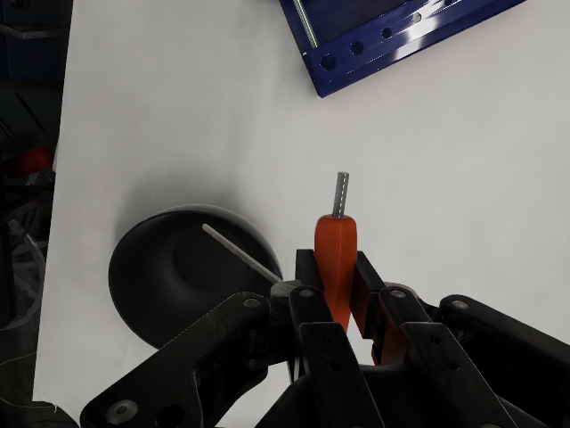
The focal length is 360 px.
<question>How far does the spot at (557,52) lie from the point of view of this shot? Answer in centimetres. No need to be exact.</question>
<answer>About 32 centimetres.</answer>
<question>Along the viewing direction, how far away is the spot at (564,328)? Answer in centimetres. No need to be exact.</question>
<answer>About 43 centimetres.</answer>
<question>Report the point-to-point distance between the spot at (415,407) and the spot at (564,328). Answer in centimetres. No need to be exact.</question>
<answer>About 47 centimetres.</answer>
